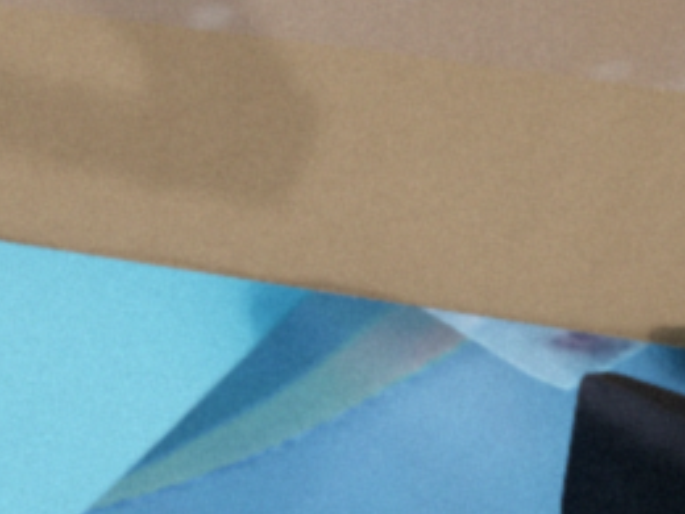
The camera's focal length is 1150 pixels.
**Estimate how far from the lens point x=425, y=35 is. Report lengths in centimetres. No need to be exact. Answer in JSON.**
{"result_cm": 10}

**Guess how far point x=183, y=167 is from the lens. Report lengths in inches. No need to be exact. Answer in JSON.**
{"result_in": 5}

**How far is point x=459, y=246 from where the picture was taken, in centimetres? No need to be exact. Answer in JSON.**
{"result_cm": 12}

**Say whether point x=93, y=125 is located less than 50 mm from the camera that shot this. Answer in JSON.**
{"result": false}

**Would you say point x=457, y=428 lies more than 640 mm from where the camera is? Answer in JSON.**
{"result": false}

